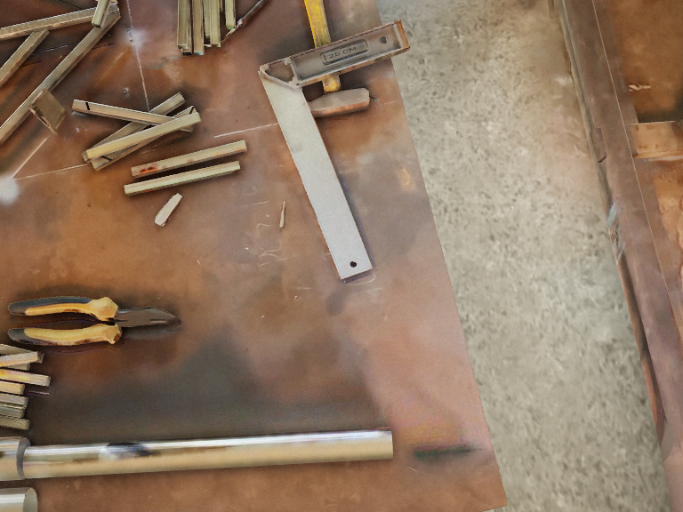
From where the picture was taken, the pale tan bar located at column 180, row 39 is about 1.08 metres away.
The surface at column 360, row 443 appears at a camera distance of 0.99 metres.
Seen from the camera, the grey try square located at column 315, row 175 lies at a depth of 1.06 metres.
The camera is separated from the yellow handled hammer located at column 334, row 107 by 1.07 metres.
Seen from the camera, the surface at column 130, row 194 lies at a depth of 1.06 metres.
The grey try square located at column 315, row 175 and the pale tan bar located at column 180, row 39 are 0.26 metres apart.
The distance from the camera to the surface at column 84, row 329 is 1.03 metres.
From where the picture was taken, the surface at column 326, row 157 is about 1.06 metres away.
